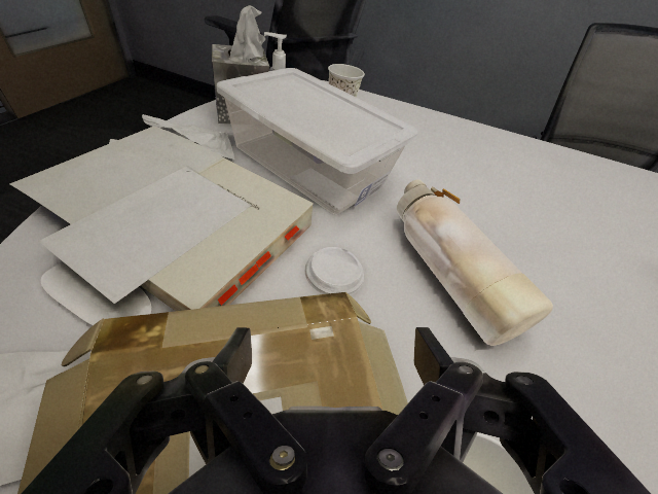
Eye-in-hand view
lateral correction for the cream textbook at (200,277): Left
the white paper sheet at (150,238) offset from fingertips along pointing direction: 22.8 centimetres
fingertip plane to the white round lid at (335,262): 27.2 centimetres
forward distance from fingertips along the gripper's axis to the cream textbook at (200,277): 19.2 centimetres
